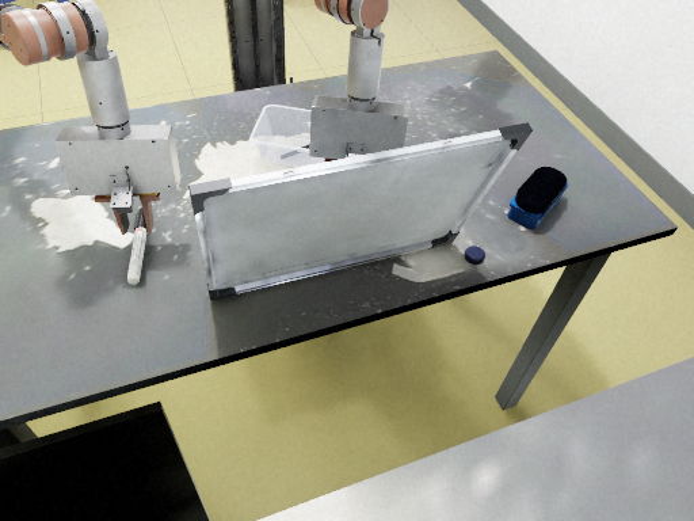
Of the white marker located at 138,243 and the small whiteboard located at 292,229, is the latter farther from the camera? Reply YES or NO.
NO
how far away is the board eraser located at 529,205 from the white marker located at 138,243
about 63.0 cm
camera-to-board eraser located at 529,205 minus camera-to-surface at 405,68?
about -34.0 cm
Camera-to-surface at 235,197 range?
about 61.6 cm
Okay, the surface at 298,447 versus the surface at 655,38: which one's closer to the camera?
the surface at 298,447
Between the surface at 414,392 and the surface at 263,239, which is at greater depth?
the surface at 414,392
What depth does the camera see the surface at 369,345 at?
about 168.4 cm
